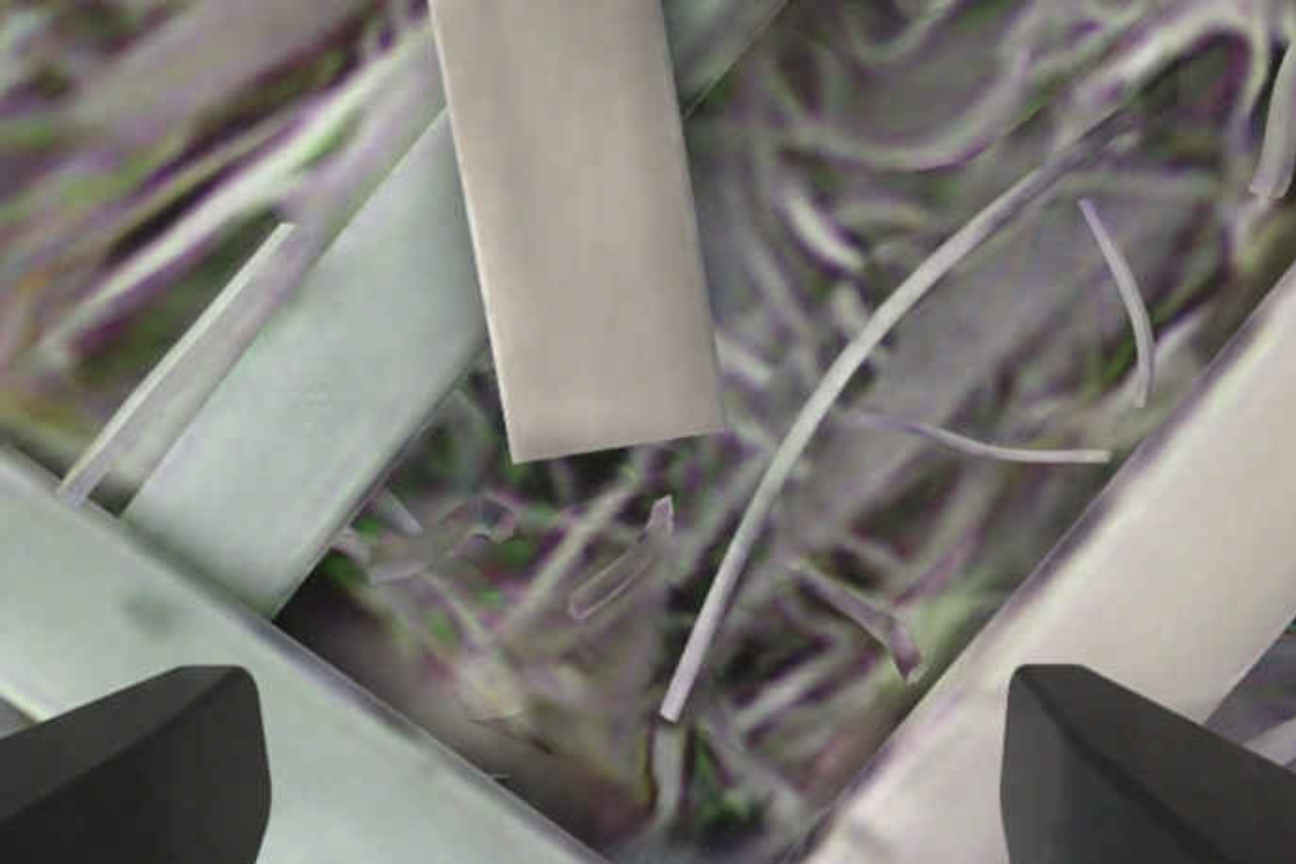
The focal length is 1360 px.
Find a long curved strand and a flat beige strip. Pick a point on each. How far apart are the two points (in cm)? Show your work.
Long curved strand: at (800, 434), depth ≈ 17.1 cm
Flat beige strip: at (546, 106), depth ≈ 13.7 cm
Gap across the image ≈ 4.1 cm
Depth gap = 17.1 − 13.7 = 3.4 cm
Distance = √(gap across the image² + depth gap²) = √(4.1² + 3.4²) = 5.3 cm
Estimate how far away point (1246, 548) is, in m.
0.16
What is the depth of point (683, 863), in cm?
19.5
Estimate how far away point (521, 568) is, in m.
0.17
